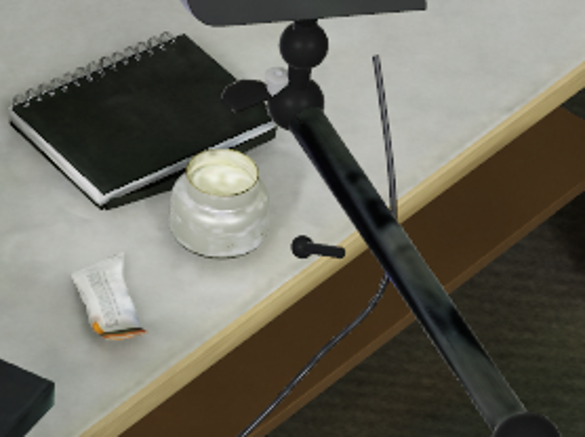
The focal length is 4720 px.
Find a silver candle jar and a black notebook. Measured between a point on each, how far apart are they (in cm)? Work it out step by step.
Silver candle jar: pixel (224, 185), depth ≈ 383.0 cm
Black notebook: pixel (112, 122), depth ≈ 392.7 cm
Offset across the image ≈ 10.0 cm
Depth offset = 392.7 - 383.0 = 9.7 cm
Distance = √(offset across the image² + depth offset²) = √(10.0² + 9.7²) = 13.9 cm
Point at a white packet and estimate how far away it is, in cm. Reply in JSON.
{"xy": [118, 316], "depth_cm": 375.6}
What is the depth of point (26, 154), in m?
3.93
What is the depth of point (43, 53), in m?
4.03
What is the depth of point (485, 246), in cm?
423.6
